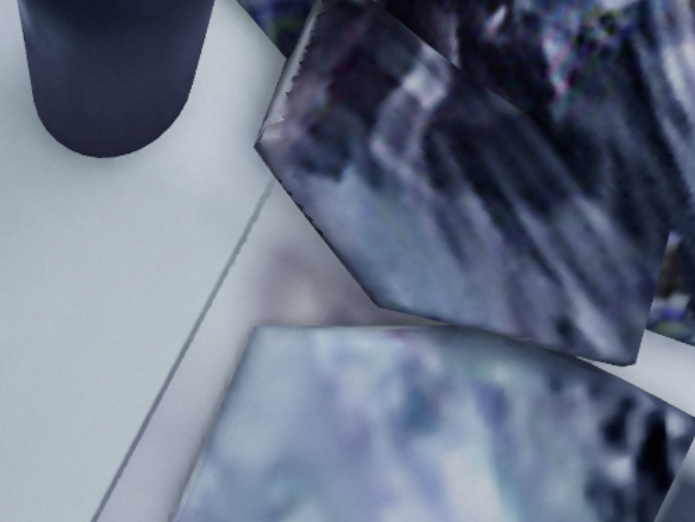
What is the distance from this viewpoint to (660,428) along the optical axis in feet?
1.744

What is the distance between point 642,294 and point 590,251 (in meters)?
0.043

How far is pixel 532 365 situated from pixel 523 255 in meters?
0.071

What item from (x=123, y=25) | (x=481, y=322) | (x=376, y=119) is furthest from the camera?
(x=481, y=322)

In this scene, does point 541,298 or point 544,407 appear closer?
point 541,298

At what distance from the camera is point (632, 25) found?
444 mm

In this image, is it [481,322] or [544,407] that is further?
[544,407]

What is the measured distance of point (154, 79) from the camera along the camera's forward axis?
339 mm

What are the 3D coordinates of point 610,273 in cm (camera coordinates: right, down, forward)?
(12.7, 0.7, 48.2)

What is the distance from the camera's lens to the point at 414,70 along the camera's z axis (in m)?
0.434

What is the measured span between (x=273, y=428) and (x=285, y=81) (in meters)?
0.166

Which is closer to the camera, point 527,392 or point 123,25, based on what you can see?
point 123,25

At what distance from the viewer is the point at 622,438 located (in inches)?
20.56

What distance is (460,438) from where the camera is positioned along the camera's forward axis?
1.587ft

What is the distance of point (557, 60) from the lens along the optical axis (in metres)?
0.447

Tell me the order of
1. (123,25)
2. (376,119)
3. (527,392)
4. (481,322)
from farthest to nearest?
(527,392)
(481,322)
(376,119)
(123,25)

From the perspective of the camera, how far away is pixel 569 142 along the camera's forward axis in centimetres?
46.0

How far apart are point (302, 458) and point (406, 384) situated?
0.064 metres

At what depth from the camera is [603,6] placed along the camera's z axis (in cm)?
43.9

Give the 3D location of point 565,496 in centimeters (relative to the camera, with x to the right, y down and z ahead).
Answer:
(11.5, 12.5, 51.0)

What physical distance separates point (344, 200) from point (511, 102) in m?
0.090

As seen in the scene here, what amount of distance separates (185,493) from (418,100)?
22.3 cm

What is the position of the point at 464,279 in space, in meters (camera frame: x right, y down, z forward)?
(0.054, 0.009, 0.454)
